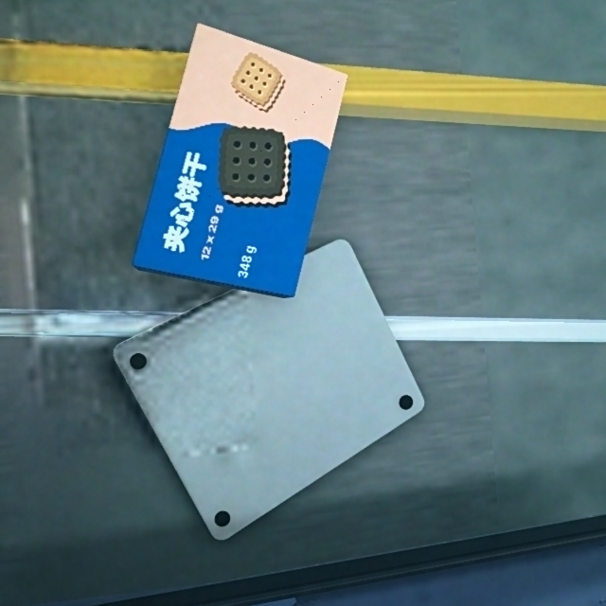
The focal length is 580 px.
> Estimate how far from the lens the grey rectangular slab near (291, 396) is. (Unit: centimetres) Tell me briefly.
Looks like 56.1 cm.
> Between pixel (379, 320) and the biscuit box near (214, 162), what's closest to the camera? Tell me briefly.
Pretty sure it's the biscuit box near (214, 162).
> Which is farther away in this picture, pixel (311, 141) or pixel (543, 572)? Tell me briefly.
Pixel (311, 141) is further.
